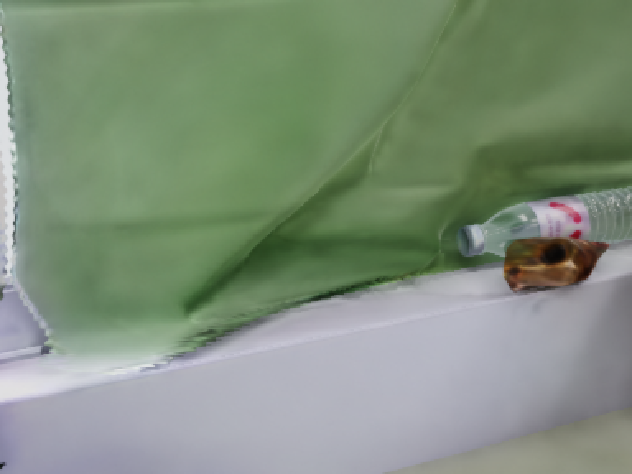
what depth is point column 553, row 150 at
66.2 cm
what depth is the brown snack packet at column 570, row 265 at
58.6 cm
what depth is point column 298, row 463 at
56.1 cm
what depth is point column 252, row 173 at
54.6 cm
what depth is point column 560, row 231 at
64.5 cm
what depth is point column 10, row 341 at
56.5 cm
